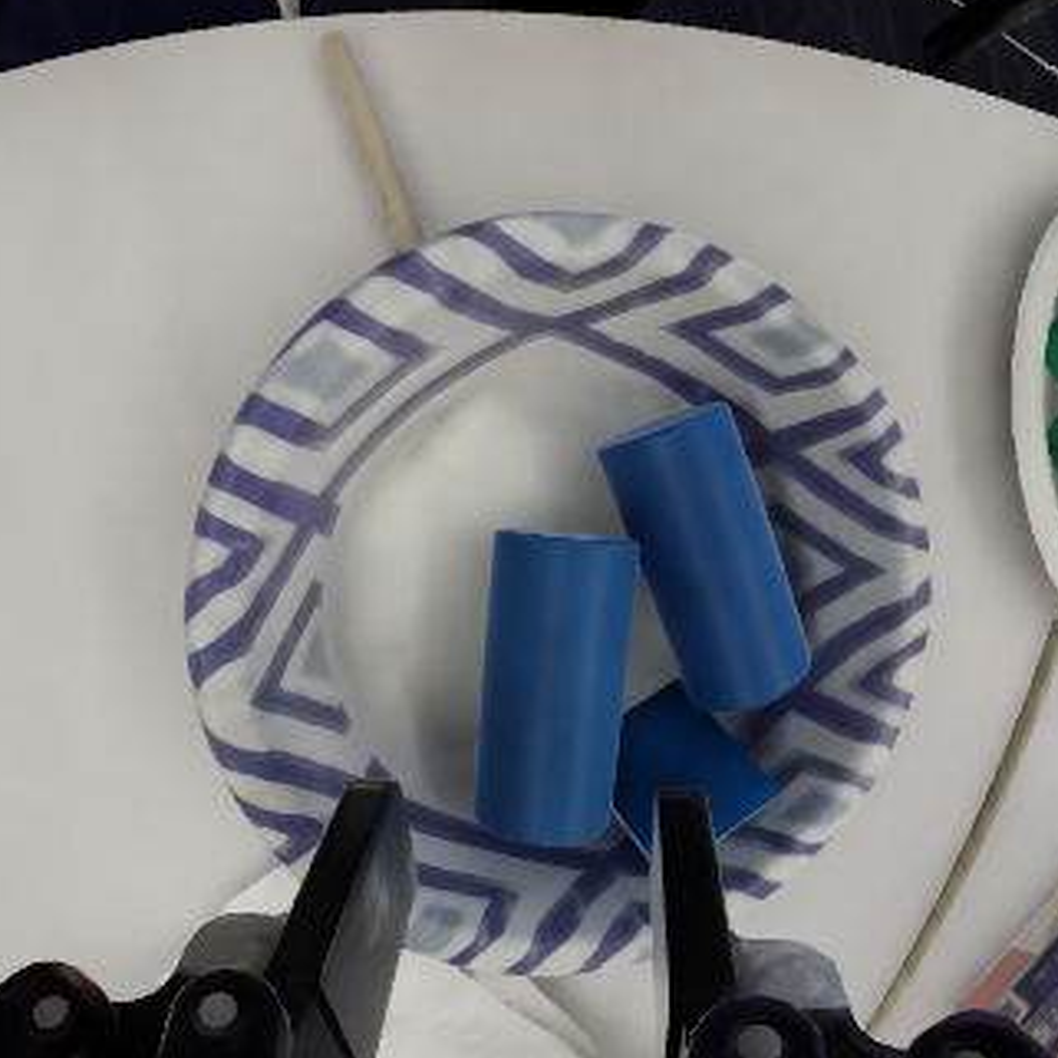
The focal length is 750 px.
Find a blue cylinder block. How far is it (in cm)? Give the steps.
Location: (561, 677)
Edge pixels: (481, 681), (622, 694)
Span in the image = sqrt((622 - 481)**2 + (694 - 681)**2) = 142 px
Actual span ~ 2.7 cm
Distance from the camera = focal length * actual span / span in the image = 750 * 2.7 / 142 = 14.3 cm
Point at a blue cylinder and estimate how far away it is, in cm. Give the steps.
Location: (693, 565)
Edge pixels: (658, 418), (759, 704)
Span in the image = sqrt((759 - 658)**2 + (704 - 418)**2) = 303 px
Actual span ~ 6.2 cm
Distance from the camera = focal length * actual span / span in the image = 750 * 6.2 / 303 = 15.3 cm
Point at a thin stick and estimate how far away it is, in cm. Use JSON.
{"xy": [1026, 723], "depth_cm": 20.6}
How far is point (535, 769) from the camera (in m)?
0.134
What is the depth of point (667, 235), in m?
0.127
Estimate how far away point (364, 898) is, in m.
0.078
